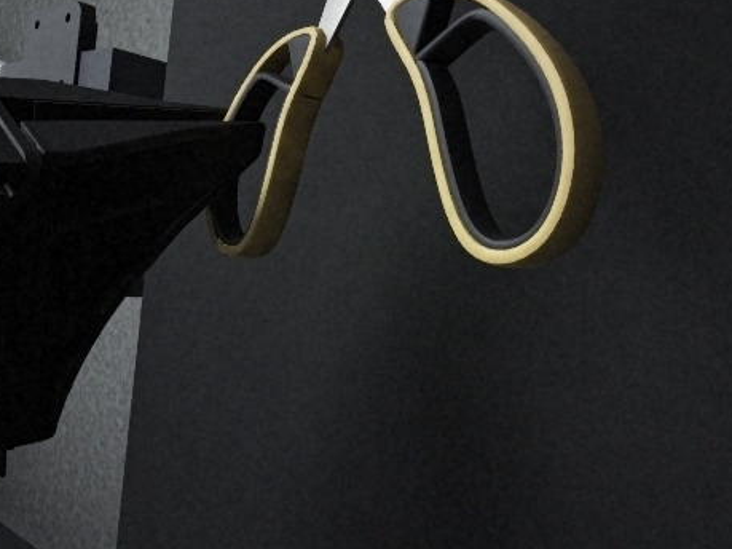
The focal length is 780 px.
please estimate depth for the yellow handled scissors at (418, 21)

About 7 inches from the camera.

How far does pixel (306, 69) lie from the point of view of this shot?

I'd say 9 inches.

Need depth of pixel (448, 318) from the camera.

Roughly 11 inches.

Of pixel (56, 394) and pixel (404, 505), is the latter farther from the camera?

yes

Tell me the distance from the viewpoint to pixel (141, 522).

15 inches or so.

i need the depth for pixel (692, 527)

Close to 8 inches.

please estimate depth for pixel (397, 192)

About 11 inches from the camera.

